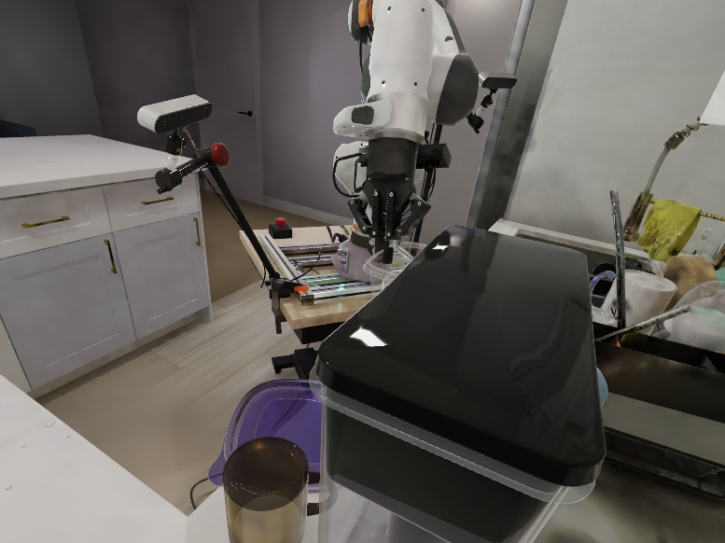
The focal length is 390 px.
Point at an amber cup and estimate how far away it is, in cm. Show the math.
Pixel: (256, 468)
Edges: (224, 501), (307, 501)
Apparent size = 307 - 224 = 83 px
Real size: about 7.0 cm
Depth = focal length * real size / apparent size = 390 * 7.0 / 83 = 32.9 cm
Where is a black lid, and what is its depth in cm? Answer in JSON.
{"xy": [488, 345], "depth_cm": 20.5}
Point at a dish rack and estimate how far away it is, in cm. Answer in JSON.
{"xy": [635, 415], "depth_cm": 42.5}
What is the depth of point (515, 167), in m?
1.400
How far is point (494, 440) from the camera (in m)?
0.152
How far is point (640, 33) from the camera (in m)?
1.078
